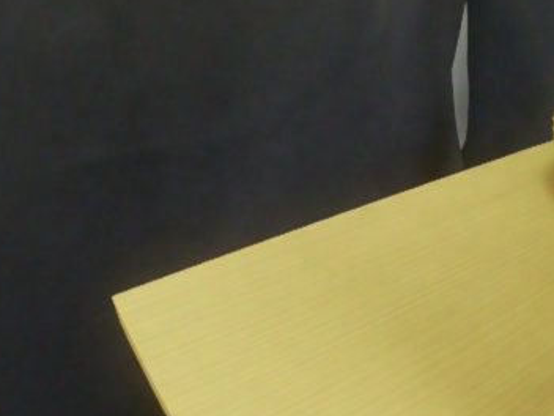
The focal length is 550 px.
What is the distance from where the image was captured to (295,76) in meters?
0.807

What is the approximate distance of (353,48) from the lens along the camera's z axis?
2.442 feet

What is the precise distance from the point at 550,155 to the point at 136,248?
1.997 feet

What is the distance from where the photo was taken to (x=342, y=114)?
2.604ft

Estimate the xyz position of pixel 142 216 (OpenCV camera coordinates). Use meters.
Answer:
(-0.208, 0.013, 0.837)

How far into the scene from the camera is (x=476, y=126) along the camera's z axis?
101.4 cm

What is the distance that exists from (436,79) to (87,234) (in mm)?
575

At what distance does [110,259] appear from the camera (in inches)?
32.05

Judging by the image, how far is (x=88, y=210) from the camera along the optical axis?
0.766 meters

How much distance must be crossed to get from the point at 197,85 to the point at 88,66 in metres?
0.178

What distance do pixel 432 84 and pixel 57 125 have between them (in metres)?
0.549

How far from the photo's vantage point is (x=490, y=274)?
36.4 cm

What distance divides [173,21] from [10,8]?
24.2 centimetres

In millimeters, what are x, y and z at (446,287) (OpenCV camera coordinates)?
(114, 54, 359)

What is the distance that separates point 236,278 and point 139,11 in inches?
19.28

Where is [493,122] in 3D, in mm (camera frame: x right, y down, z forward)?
(403, -165, 972)

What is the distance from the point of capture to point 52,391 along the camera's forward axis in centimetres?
80.5

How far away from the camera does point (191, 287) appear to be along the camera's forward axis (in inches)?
15.49
